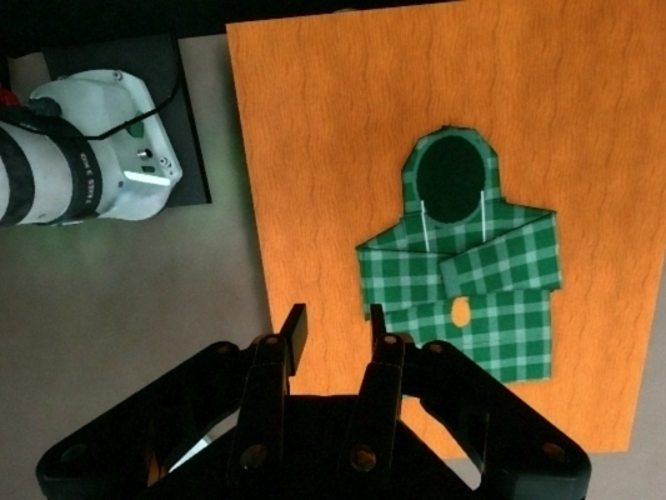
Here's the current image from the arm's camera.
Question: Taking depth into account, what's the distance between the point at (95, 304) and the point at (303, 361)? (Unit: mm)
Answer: 430

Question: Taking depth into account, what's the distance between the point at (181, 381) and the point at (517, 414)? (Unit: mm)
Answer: 108

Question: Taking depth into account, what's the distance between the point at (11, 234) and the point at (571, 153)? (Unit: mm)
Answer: 928

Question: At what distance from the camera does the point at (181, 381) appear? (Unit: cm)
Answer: 9.9

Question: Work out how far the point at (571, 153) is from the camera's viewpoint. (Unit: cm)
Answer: 33.7

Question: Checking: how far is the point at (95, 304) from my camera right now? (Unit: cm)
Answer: 56.7

